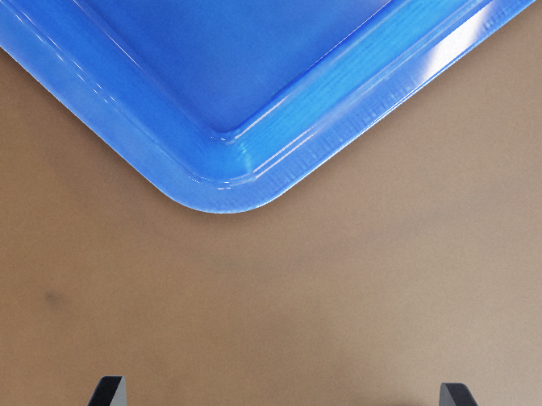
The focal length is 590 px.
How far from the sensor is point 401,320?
12.42 inches

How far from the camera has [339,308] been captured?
1.009ft

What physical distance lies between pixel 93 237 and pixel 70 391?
0.332 feet

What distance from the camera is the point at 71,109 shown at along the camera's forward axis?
0.706 feet

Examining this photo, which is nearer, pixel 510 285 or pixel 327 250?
pixel 327 250

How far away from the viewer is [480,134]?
26.5cm

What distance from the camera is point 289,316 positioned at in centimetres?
30.7

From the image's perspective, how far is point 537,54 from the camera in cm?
24.9

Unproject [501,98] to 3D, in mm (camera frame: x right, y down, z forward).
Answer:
(100, -45, 257)

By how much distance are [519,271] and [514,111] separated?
90 mm

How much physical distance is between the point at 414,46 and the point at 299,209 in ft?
0.305

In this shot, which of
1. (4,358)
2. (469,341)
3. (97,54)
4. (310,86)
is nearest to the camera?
(97,54)

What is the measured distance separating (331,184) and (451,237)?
6.9 centimetres

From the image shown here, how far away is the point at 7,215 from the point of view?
0.264m

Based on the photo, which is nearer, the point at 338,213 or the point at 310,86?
the point at 310,86

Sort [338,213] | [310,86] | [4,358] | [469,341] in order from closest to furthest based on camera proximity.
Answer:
[310,86], [338,213], [4,358], [469,341]

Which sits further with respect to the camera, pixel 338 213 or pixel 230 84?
pixel 338 213

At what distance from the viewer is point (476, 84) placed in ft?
0.831

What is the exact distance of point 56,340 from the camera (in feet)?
0.988

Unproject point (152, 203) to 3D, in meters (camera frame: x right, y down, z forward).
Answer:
(-0.054, 0.000, 0.267)

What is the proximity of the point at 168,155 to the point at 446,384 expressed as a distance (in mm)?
131

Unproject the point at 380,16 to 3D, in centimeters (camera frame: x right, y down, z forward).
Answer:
(4.3, -7.3, 23.2)

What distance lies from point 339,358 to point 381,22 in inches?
7.14
